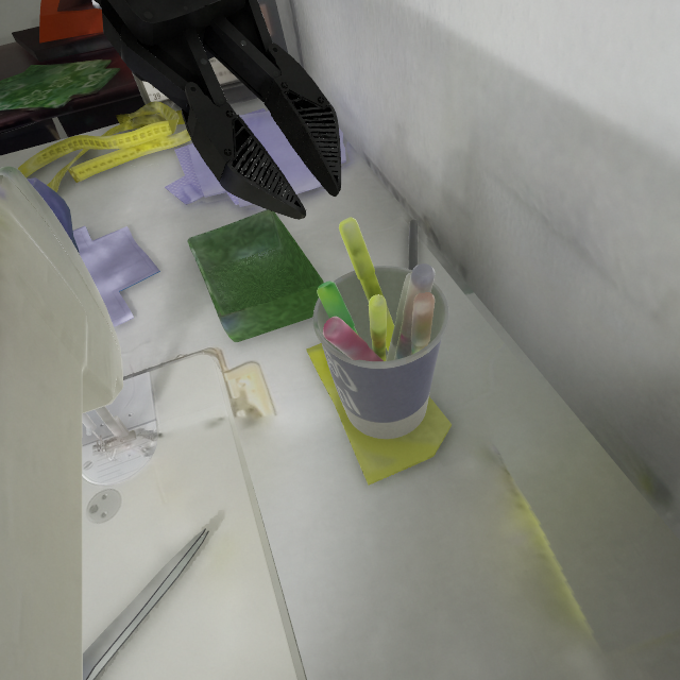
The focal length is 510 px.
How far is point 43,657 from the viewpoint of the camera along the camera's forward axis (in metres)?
0.146

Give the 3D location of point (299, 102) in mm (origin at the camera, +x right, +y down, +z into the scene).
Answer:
(-26, -151, 325)

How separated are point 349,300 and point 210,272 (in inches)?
8.75

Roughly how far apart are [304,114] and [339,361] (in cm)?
15.8

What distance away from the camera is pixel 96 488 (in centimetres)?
37.4

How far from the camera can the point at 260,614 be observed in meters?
0.305

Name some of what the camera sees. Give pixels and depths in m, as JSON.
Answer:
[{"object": "yellow marker", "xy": [352, 235], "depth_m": 0.319}, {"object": "dark green box", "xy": [269, 298], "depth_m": 0.486}, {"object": "purple pen cup", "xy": [402, 407], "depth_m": 0.334}, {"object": "yellow tape measure", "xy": [148, 137], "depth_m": 0.687}, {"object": "grey scissors", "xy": [157, 589], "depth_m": 0.310}]

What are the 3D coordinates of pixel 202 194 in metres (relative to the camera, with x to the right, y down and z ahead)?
(-0.167, -0.176, 0.618)

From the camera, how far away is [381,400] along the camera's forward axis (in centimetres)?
32.3

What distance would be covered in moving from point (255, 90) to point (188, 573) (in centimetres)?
31.6

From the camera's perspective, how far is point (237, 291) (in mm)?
498

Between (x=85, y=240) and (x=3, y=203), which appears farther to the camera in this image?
(x=85, y=240)

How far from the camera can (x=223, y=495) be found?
359 millimetres

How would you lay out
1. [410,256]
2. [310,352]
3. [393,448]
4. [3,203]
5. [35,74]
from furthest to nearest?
1. [35,74]
2. [410,256]
3. [310,352]
4. [393,448]
5. [3,203]

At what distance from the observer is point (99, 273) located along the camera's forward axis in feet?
1.761

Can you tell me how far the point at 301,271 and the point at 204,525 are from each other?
0.246 m

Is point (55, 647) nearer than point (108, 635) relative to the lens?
Yes

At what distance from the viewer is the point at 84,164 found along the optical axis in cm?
67.4
